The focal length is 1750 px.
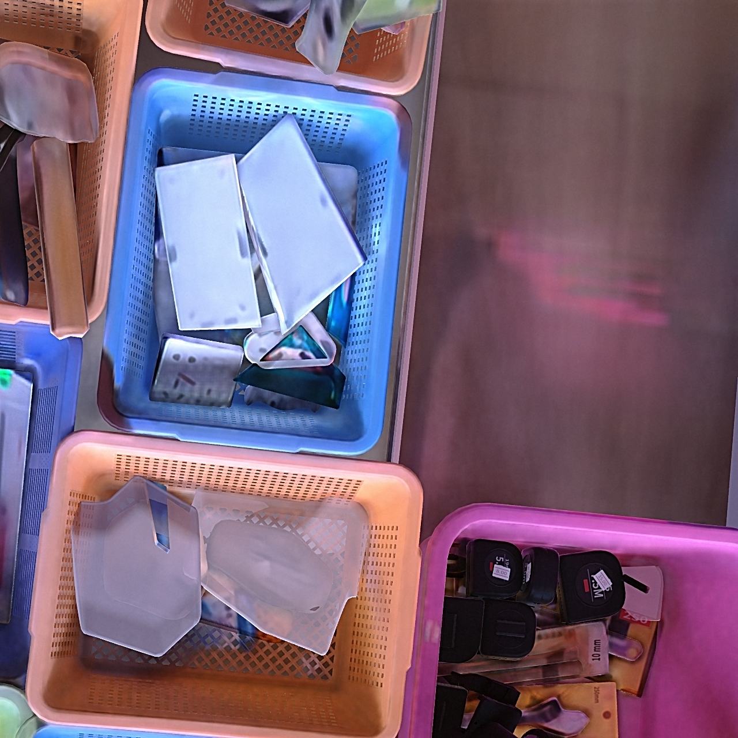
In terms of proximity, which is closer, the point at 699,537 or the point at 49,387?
the point at 49,387

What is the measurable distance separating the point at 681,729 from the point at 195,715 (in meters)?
0.682

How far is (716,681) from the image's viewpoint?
203.1cm

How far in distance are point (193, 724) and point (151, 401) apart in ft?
1.106

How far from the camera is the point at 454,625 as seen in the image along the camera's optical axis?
2.115 metres

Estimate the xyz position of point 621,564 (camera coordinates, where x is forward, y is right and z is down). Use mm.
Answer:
(2211, 319, 247)

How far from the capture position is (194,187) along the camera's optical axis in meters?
1.783

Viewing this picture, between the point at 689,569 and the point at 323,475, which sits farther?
the point at 689,569

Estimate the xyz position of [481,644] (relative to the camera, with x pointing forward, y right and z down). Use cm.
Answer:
(212.4, 13.7, 33.5)

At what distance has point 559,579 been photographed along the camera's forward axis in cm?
216.2

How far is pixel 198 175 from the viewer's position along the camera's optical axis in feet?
5.852

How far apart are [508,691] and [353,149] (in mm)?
673

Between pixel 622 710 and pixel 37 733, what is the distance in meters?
0.817

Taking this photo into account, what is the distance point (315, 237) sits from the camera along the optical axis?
5.897 feet

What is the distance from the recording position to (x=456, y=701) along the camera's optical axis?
211.5 centimetres

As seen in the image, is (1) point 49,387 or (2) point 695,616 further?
(2) point 695,616

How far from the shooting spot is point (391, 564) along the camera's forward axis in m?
1.778
